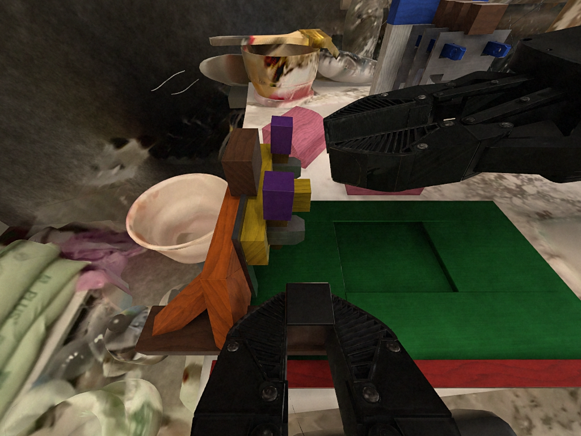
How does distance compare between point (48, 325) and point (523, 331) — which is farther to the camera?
point (48, 325)

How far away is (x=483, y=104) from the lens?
132 millimetres

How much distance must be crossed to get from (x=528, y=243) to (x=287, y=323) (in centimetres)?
25.6

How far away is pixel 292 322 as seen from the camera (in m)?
0.093

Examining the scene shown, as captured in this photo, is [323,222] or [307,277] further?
[323,222]

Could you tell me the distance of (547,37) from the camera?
0.123 meters

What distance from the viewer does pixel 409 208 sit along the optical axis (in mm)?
232

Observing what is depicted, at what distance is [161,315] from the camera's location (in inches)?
5.02

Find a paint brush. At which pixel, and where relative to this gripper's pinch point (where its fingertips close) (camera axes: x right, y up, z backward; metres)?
(316, 37), offset (0.039, 0.391, -0.266)

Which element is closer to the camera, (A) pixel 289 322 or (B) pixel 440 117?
(A) pixel 289 322

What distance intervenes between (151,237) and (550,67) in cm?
69.6

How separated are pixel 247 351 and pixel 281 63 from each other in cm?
42.6

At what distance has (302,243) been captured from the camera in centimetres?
20.2

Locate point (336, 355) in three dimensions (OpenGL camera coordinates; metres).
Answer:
(0.019, -0.057, -0.087)

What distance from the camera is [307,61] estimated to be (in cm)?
37.8

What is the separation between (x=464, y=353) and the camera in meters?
0.144

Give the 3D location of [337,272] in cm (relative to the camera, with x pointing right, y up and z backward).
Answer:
(4.1, -4.7, -18.2)

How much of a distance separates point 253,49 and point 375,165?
47.9 cm
